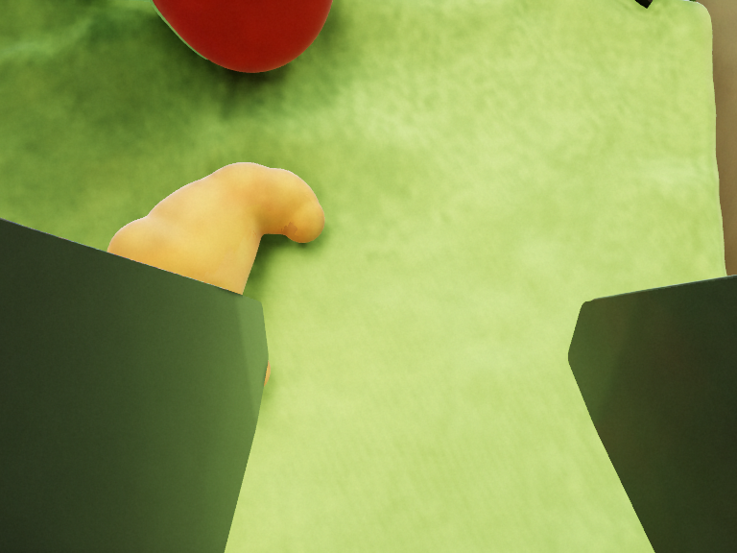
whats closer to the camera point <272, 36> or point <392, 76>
point <272, 36>
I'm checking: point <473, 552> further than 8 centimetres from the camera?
yes
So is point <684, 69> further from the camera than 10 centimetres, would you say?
yes
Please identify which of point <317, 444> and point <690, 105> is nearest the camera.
point <317, 444>
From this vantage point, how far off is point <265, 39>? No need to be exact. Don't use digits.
fourteen centimetres
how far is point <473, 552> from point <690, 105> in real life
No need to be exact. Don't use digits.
fourteen centimetres
